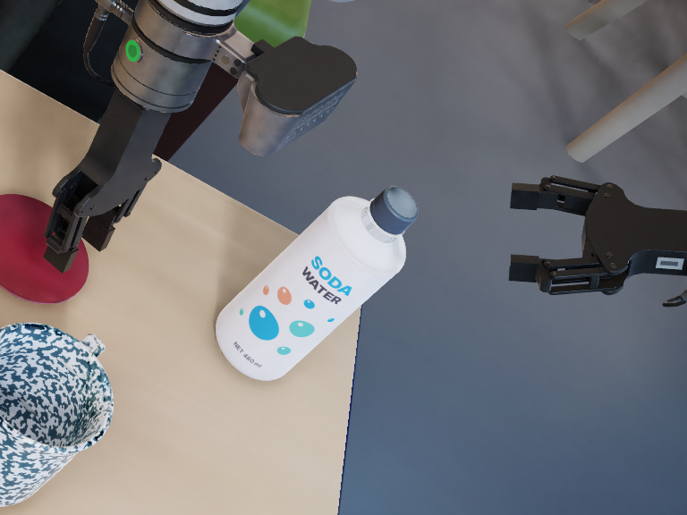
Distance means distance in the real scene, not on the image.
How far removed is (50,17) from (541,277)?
540 mm

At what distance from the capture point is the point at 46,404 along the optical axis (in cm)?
105.5

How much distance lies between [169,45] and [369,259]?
227 millimetres

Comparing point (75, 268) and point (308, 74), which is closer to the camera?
point (308, 74)

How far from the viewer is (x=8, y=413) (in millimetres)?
1066

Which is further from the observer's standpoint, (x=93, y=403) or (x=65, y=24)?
(x=65, y=24)

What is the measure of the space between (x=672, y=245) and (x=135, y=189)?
0.370m

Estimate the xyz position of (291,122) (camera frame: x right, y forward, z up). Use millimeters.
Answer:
(-31, 970, 80)

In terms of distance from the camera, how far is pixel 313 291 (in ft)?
3.783

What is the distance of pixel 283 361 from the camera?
3.961 ft

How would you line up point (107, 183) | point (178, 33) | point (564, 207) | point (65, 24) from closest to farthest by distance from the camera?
point (178, 33) → point (107, 183) → point (564, 207) → point (65, 24)

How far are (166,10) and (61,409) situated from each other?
0.265m

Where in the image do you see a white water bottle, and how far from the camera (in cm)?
(252, 324), 119.2 cm

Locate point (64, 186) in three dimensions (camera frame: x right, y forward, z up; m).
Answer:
(-0.180, 1.059, 0.046)

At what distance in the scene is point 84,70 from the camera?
4.743 ft

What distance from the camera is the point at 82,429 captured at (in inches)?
40.13

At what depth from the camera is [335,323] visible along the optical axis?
118.0 cm

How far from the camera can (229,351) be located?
1213mm
